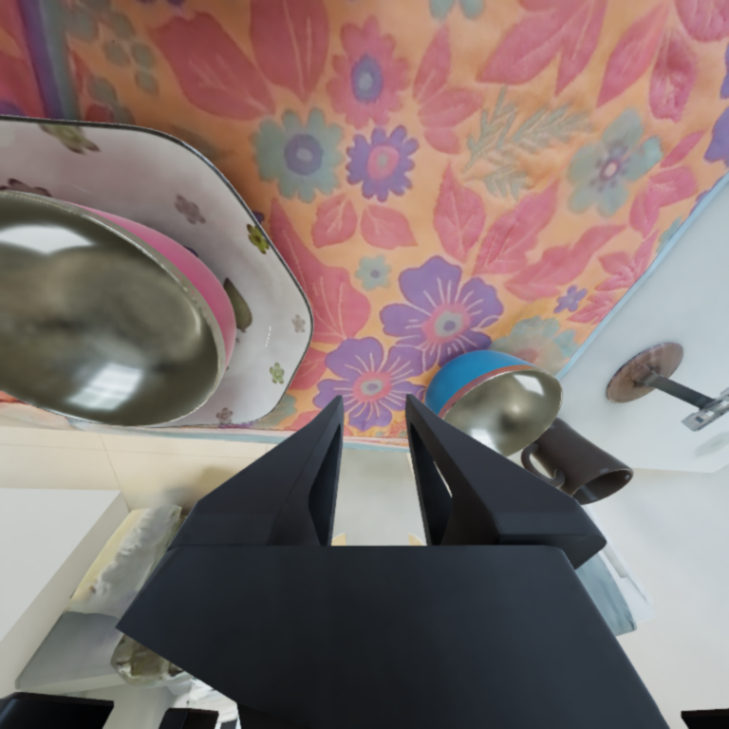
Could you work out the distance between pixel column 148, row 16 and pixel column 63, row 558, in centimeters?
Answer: 196.0 centimetres
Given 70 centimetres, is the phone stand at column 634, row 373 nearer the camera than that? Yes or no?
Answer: yes
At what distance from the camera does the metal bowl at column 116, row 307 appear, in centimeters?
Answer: 14.9 centimetres
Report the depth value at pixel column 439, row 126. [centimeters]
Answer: 14.2 centimetres
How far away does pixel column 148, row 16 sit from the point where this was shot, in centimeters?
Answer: 10.6 centimetres
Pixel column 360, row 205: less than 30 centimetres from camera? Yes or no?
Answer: yes
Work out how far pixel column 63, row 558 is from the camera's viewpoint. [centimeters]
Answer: 104.4 centimetres
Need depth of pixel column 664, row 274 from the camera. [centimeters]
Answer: 23.0 centimetres
